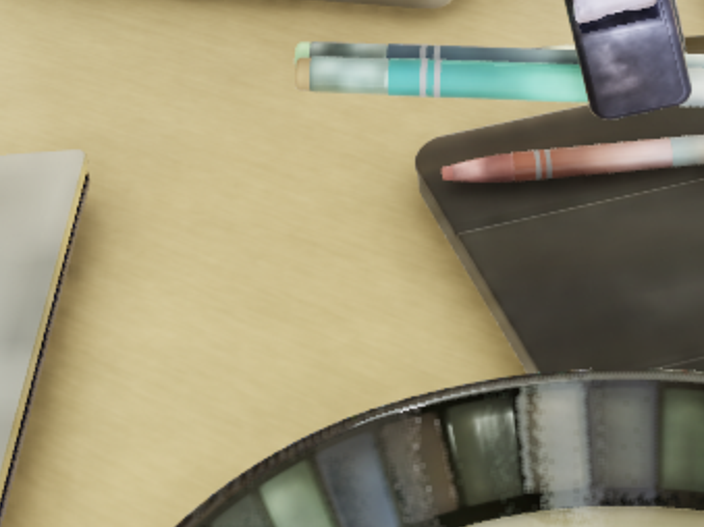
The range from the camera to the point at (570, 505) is 377 millimetres.
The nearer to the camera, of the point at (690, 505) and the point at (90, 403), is the point at (690, 505).
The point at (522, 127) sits 552 millimetres from the camera.
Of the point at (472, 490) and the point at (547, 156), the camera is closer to the point at (472, 490).
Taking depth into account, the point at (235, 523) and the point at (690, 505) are 94 millimetres apart.
